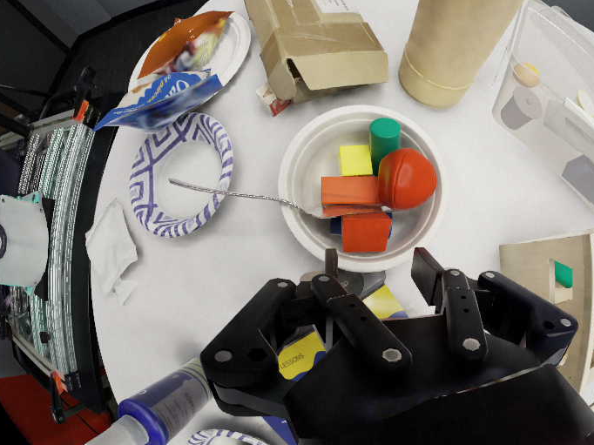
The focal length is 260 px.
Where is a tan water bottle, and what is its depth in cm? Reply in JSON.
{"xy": [446, 19], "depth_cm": 17.4}
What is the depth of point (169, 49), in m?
0.288
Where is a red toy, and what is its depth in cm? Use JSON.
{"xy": [405, 177], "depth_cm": 20.8}
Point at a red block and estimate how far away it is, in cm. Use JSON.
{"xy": [365, 233], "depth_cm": 21.5}
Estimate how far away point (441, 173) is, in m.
0.225
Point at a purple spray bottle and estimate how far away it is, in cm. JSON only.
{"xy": [155, 430], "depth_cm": 11.6}
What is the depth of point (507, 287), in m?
0.096
